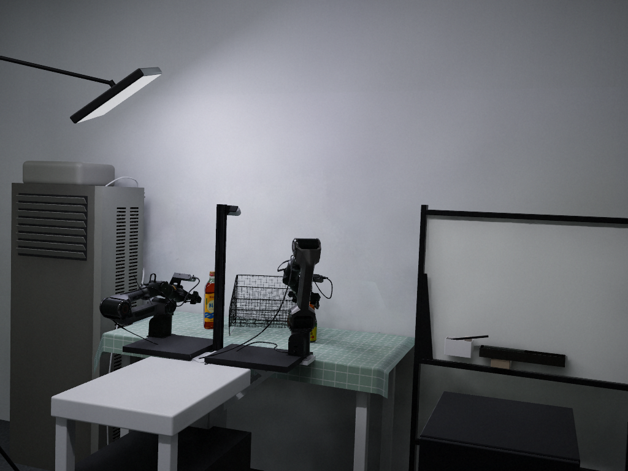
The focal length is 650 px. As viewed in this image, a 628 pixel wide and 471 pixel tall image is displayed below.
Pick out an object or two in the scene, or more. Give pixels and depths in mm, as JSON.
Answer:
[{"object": "long black bar", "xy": [527, 357], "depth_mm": 2398}, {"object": "black wire rack", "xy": [232, 317], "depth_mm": 2821}]

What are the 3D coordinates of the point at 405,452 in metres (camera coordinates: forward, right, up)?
(2.982, 0.417, -0.994)

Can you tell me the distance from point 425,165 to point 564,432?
135.2 centimetres

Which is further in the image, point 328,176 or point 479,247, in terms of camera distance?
point 328,176

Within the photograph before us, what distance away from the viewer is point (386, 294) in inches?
117.24

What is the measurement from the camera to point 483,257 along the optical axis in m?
2.494

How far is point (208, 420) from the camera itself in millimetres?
2310

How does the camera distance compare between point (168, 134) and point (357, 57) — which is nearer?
point (357, 57)

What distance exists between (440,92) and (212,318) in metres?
1.422

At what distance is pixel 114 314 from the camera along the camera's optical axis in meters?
2.342

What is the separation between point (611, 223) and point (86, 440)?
246.6cm

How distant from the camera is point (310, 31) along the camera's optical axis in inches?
119.92

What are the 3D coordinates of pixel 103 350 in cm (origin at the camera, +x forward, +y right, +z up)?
(279.4, -90.3, -49.3)

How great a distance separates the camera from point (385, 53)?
2929mm

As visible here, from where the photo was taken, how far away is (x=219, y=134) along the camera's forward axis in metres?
3.232

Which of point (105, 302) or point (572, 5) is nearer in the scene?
point (105, 302)

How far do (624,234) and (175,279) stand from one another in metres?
1.728

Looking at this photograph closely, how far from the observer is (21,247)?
10.288ft
